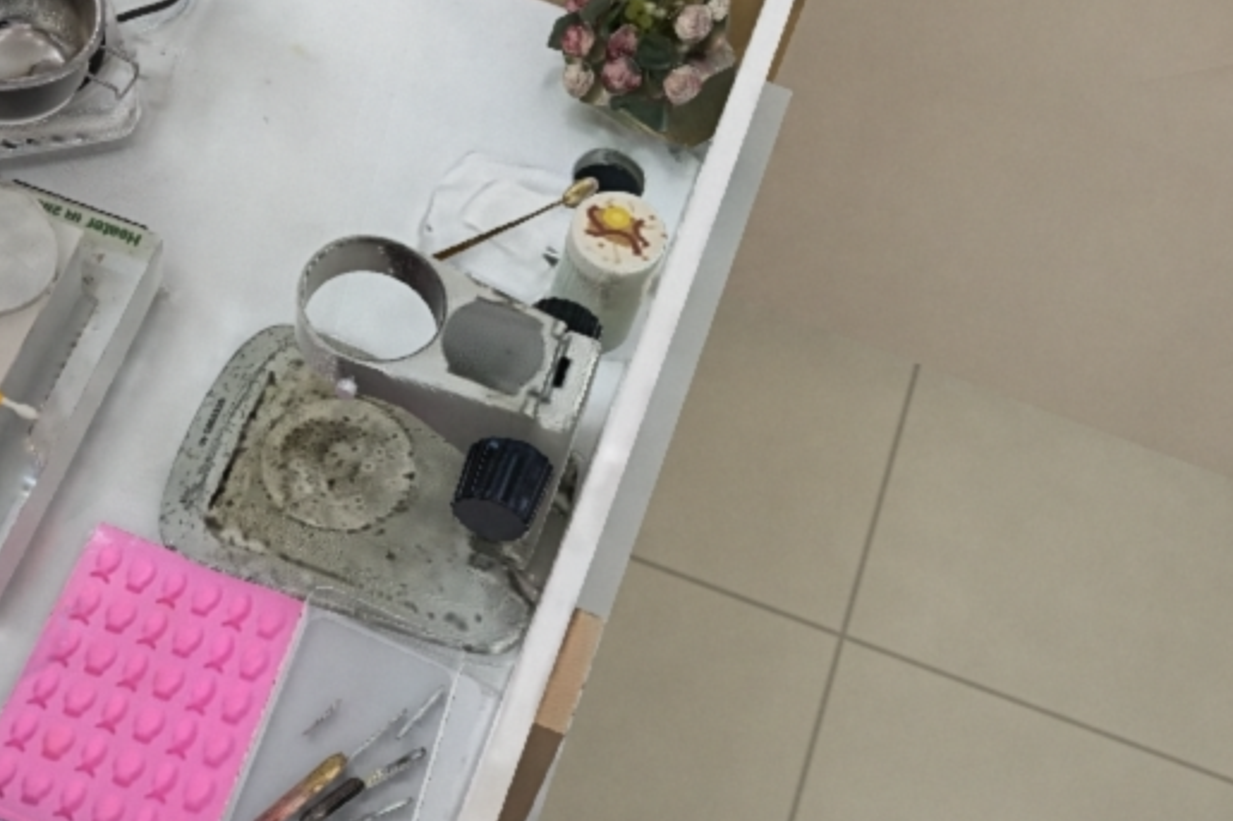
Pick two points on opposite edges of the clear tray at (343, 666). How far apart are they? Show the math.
True span ≈ 10.7 cm
Opposite edges: (261, 714), (428, 780)
Span in pixels = √((428 − 261)² + (780 − 714)²) = 180 px
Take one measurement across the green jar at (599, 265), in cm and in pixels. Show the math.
True span ≈ 6.2 cm
Opposite edges: (563, 250), (648, 287)
Span in pixels = √((648 − 563)² + (287 − 250)²) = 93 px
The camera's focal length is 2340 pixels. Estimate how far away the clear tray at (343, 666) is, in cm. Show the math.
Depth = focal length × true span / span in pixels = 2340 × 10.7 / 180 = 139.1 cm
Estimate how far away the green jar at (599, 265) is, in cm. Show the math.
Depth = focal length × true span / span in pixels = 2340 × 6.2 / 93 = 156.0 cm
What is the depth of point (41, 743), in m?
1.366
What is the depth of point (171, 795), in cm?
136.1
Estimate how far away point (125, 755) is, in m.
1.371
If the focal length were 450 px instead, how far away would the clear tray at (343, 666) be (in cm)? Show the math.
Depth = focal length × true span / span in pixels = 450 × 10.7 / 180 = 26.8 cm
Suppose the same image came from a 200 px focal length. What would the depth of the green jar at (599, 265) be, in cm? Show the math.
Depth = focal length × true span / span in pixels = 200 × 6.2 / 93 = 13.3 cm
